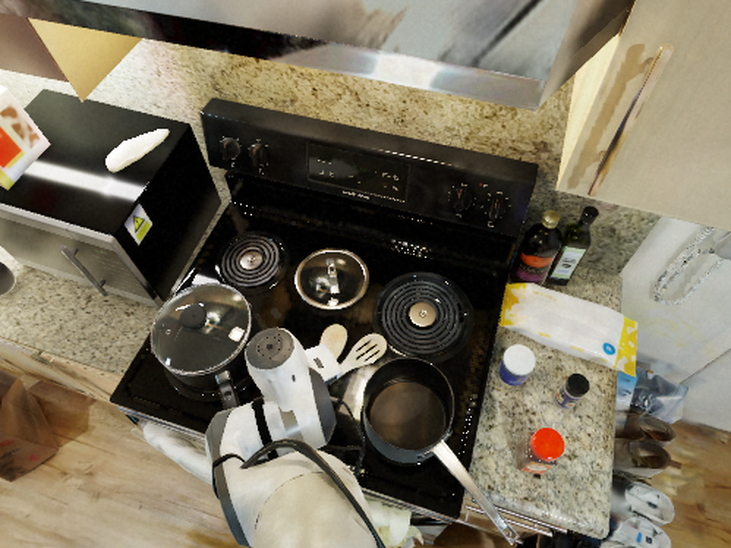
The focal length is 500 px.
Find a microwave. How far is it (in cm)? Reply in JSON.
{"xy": [170, 186], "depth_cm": 115.8}
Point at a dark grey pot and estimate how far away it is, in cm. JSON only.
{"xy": [403, 413], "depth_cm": 101.3}
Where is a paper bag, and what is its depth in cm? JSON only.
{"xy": [5, 434], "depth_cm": 154.7}
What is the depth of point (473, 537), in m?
1.693
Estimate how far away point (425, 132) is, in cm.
106.6
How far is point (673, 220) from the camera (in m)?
1.078
